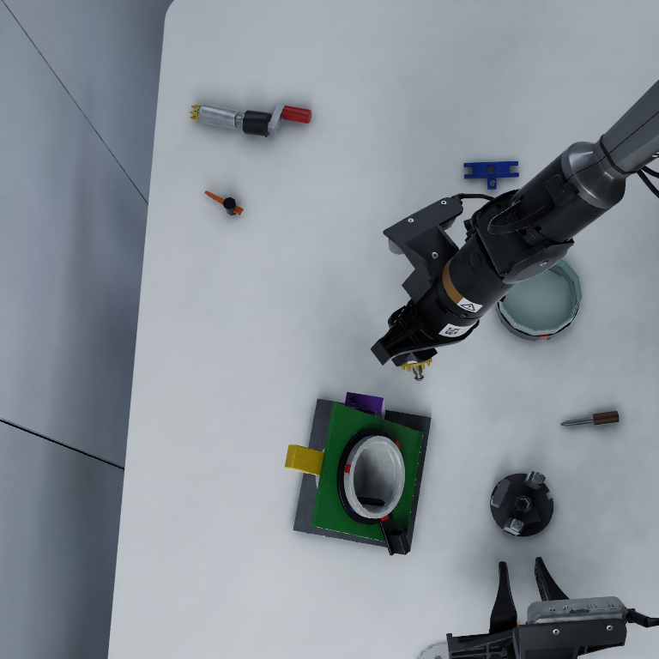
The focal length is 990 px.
Input: Pick the farther one: the point at 115,58 or the stand at 337,426.
Output: The point at 115,58.
Input: Any idea how far the stand at 337,426 is from the blue h-shaped plate at 477,171?
Output: Roughly 0.370 m.
Input: How far off is the point at 104,155 from whoever took this picture?
Output: Roughly 1.318 m.
Input: Camera distance of the case at 372,480?
Output: Roughly 0.998 m.
Input: Please compare the blue h-shaped plate at 477,171 and the point at 124,335 and say which is nearer to the camera.
Output: The blue h-shaped plate at 477,171.
